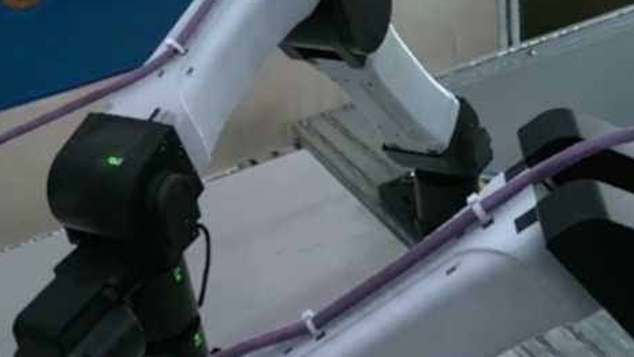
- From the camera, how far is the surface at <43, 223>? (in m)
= 1.311
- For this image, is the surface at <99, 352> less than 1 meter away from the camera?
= yes
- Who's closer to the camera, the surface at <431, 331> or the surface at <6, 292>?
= surface at <431, 331>
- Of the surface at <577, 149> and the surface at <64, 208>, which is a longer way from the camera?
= surface at <64, 208>
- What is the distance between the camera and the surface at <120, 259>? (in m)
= 0.675
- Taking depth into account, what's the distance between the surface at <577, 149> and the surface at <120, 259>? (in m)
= 0.305
